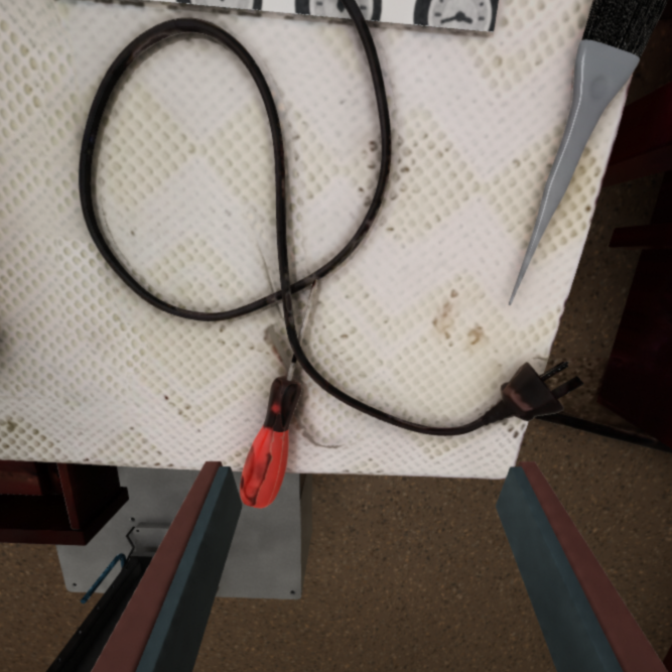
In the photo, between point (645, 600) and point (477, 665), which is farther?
point (477, 665)

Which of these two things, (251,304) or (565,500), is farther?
(565,500)

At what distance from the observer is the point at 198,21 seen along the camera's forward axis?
0.595 ft

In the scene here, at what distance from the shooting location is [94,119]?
196mm

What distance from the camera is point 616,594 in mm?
62

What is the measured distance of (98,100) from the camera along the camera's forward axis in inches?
7.62

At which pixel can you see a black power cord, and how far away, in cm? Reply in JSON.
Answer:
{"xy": [524, 395], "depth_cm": 20.0}

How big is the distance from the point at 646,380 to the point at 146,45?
1.176 metres

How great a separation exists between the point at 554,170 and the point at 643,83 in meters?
1.064

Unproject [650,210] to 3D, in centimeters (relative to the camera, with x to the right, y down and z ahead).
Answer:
(86.9, -34.3, 88.5)

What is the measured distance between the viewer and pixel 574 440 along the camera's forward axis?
1.056m

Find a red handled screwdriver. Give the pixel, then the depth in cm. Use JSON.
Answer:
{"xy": [255, 483], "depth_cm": 21.8}

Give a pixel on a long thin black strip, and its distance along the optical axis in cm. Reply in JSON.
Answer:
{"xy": [633, 439], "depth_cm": 100.3}

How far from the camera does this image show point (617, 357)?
0.956 meters

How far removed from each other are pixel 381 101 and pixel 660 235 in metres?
0.942

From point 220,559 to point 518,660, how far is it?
6.303ft

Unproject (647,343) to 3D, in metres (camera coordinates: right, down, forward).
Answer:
(0.845, 0.022, 0.858)

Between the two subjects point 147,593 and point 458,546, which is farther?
point 458,546

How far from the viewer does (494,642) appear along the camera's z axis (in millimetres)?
1278

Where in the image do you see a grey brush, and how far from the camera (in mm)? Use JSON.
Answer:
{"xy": [603, 51], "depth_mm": 168}

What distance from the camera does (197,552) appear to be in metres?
0.076
